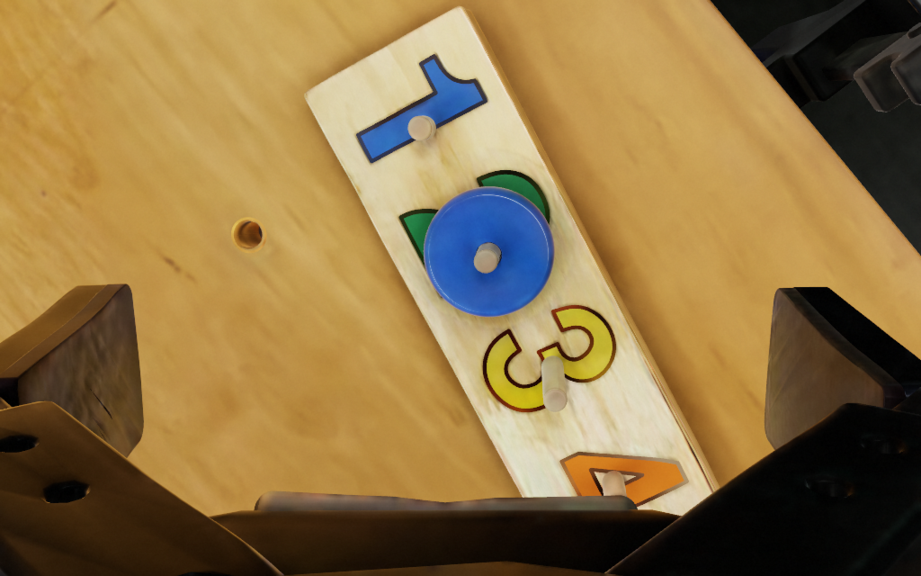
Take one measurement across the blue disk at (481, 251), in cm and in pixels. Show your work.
Actual span ~ 3.8 cm
Edges: (423, 251), (554, 251)
Span in pixels = 554 - 423 = 131 px
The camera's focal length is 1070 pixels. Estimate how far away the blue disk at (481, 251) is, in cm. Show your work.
Depth = focal length * actual span / span in pixels = 1070 * 3.8 / 131 = 31.0 cm
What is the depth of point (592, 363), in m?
0.32
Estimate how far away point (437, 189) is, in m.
0.32
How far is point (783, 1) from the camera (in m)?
1.05
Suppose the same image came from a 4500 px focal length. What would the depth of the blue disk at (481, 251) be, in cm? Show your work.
Depth = focal length * actual span / span in pixels = 4500 * 3.8 / 131 = 130.5 cm
